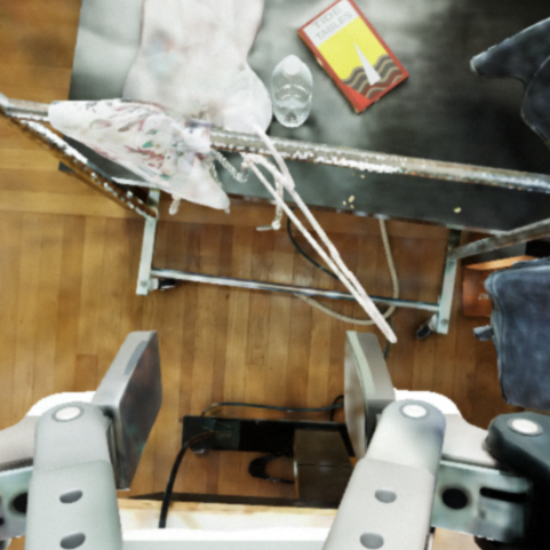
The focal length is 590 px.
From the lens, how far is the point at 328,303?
1479 mm

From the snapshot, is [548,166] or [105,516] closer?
[105,516]

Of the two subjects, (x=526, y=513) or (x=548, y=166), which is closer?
(x=526, y=513)

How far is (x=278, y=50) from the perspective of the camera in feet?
3.439

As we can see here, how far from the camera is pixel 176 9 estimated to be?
102.1cm

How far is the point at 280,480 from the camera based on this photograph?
1454 mm

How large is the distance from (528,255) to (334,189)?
380 mm

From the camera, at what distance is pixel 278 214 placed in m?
1.078

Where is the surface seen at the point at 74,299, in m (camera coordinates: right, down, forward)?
(-0.503, 0.061, 1.491)

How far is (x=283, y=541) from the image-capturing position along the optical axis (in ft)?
0.274

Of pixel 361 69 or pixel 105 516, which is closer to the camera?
pixel 105 516

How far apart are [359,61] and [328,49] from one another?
0.186 ft

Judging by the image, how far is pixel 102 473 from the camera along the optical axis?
3.41 inches

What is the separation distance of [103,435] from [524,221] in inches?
40.96

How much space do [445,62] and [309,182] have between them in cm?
31.8

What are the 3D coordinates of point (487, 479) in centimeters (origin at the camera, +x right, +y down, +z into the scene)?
(3.7, 3.6, 10.2)

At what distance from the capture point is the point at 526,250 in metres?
1.076
